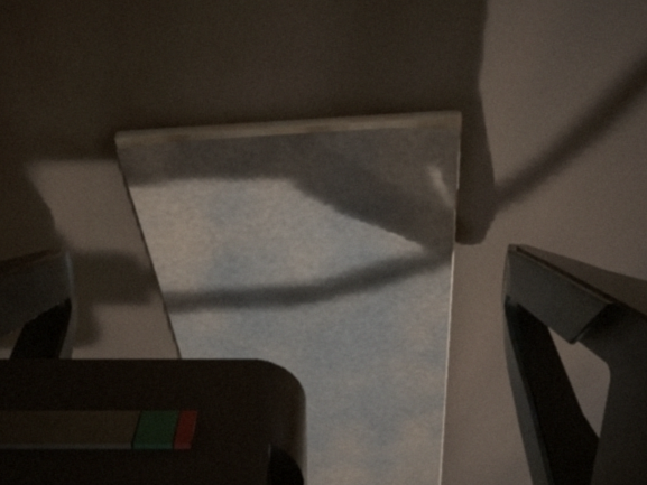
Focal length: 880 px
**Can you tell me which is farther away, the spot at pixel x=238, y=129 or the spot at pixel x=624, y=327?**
I think the spot at pixel x=238, y=129.

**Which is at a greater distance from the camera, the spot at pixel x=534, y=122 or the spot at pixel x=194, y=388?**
The spot at pixel x=534, y=122 is farther.

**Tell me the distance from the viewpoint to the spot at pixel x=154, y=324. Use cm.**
Estimated at 21 centimetres.

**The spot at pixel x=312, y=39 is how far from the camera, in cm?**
15 centimetres from the camera.

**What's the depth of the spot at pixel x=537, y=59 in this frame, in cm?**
Roughly 15 centimetres.

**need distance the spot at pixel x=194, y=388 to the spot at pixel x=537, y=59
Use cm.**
Approximately 9 centimetres.

